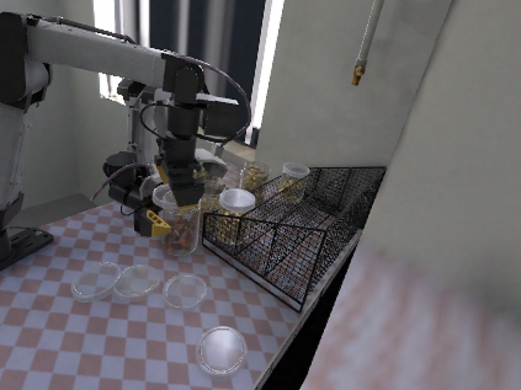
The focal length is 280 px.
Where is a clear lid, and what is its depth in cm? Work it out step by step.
Location: (222, 354)
Opposite edges: (194, 354), (247, 354)
Size in pixels = 247 - 194 = 53 px
Real size ≈ 8.6 cm
Distance from the camera = focal length · real size / size in pixels = 280 · 8.6 / 53 = 45.4 cm
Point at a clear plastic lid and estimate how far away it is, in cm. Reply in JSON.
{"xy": [83, 289], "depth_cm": 51.0}
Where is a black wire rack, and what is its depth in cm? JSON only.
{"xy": [276, 229], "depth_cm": 54.0}
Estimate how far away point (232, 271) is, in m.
0.634
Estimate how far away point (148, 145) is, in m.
0.732
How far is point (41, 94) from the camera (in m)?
0.458
